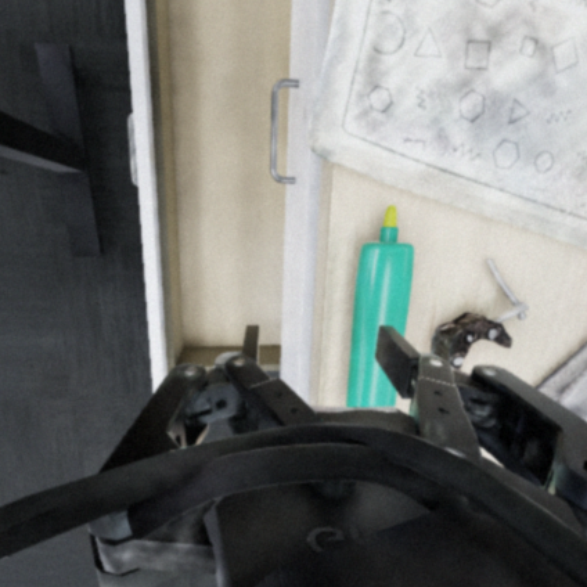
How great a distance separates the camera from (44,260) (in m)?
0.953

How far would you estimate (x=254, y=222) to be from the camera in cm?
51.6

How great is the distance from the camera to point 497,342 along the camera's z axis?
285 mm

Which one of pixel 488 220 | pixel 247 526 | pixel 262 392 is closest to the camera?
pixel 247 526

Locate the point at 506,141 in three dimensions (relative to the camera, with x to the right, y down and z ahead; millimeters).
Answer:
(174, -127, 254)

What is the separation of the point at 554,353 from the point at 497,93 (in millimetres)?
261

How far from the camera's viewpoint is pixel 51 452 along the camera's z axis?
43.81 inches

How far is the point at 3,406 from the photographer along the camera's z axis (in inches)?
40.78

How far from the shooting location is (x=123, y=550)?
62mm

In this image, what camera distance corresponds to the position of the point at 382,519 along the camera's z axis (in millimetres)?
64

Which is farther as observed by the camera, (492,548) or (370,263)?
(370,263)

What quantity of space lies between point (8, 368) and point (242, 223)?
1.153 m

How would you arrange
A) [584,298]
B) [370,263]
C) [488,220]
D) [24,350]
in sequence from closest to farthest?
[370,263], [488,220], [584,298], [24,350]

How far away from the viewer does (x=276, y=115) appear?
0.321 meters

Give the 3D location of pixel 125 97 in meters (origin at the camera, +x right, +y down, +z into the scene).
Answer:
(-0.547, -0.635, 0.895)

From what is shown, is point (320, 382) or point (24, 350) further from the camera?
point (24, 350)

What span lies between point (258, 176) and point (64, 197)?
2.478ft

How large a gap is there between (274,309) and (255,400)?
1.550 feet

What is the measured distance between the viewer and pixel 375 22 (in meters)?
0.214

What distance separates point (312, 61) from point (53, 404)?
1.399 meters

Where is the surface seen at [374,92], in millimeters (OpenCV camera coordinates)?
(60, -154, 225)

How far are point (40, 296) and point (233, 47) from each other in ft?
3.421

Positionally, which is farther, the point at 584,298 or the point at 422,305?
the point at 584,298
